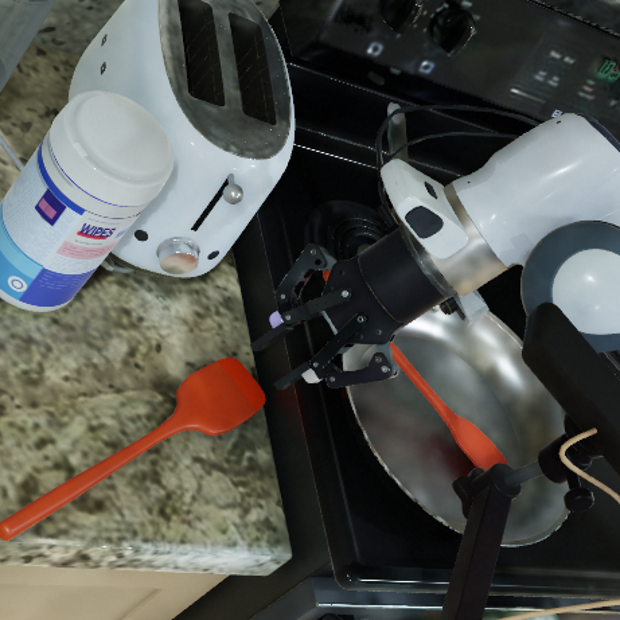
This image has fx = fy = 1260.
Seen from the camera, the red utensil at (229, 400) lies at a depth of one hundred twenty-seven centimetres.
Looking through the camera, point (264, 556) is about one hundred twenty centimetres away.
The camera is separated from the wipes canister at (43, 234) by one hundred twelve centimetres.
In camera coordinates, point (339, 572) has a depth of one hundred sixteen centimetres.
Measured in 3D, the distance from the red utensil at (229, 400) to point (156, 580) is twenty centimetres.
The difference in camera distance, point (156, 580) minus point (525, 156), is twenty-five centimetres.
